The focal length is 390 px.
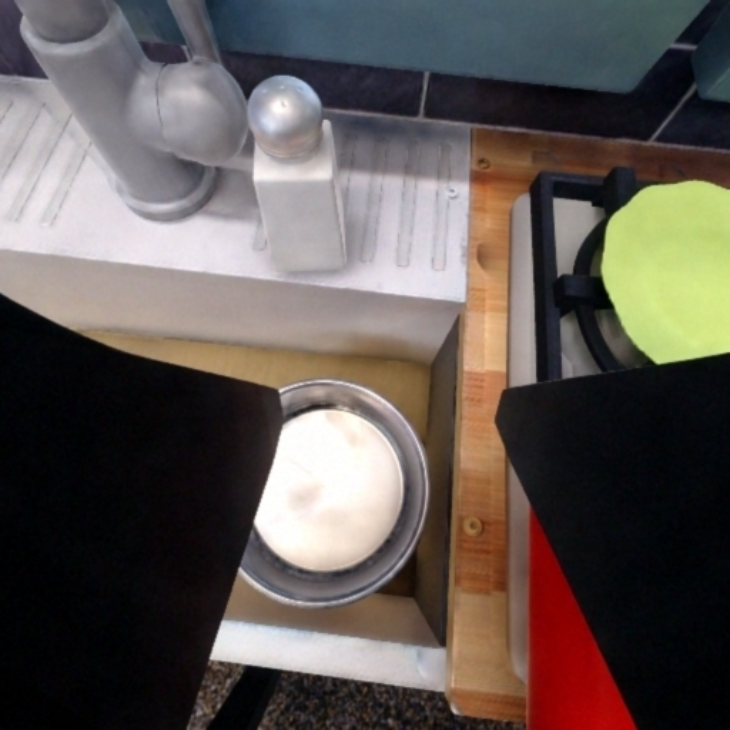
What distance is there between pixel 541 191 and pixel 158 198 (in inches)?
7.26

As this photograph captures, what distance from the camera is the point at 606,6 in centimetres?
13.8

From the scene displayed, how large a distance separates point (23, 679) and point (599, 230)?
20.9 centimetres

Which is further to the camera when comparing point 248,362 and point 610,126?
point 248,362

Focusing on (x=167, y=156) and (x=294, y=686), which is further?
(x=294, y=686)

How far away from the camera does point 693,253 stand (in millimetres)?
158

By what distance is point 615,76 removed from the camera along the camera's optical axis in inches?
6.40

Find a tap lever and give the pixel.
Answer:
[191,99]

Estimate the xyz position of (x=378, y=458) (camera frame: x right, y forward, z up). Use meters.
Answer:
(0.007, 0.203, -0.049)

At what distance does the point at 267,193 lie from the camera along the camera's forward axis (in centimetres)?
14.3

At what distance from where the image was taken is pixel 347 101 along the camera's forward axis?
0.22 metres

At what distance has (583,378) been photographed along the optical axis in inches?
2.57

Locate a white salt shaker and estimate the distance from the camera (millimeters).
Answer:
(298, 156), 132 millimeters

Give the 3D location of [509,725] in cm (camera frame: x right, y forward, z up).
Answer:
(21.0, 55.9, -52.2)

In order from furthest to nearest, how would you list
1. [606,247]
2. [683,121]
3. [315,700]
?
[315,700] > [683,121] > [606,247]

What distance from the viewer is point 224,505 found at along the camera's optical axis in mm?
67

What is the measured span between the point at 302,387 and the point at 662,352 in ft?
0.48

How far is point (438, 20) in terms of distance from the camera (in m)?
0.15

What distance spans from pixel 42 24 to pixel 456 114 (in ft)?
0.60
